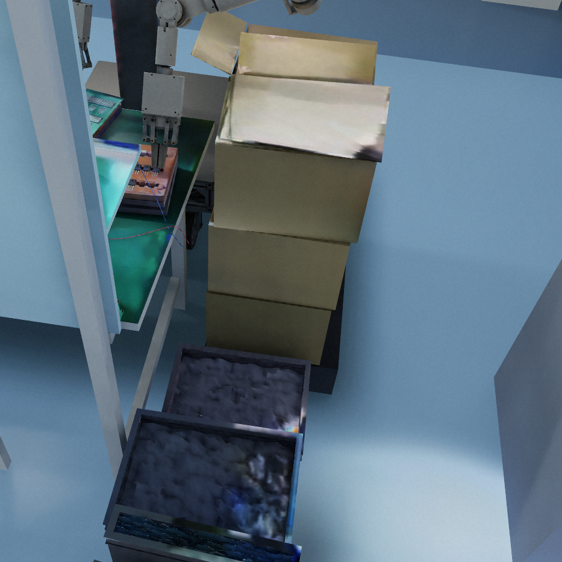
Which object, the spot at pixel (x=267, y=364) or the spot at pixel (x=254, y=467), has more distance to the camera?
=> spot at pixel (x=267, y=364)
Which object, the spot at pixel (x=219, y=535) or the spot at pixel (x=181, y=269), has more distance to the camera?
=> spot at pixel (x=181, y=269)
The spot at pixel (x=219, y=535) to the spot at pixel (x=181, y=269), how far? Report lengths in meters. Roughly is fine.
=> 1.0
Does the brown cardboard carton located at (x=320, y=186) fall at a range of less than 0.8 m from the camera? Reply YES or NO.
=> NO
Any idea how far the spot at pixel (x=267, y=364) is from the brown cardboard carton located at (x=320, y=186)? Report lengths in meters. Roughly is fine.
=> 0.7
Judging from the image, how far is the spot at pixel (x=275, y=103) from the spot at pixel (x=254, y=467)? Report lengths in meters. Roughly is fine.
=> 0.9
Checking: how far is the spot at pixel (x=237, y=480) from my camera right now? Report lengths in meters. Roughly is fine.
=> 1.7
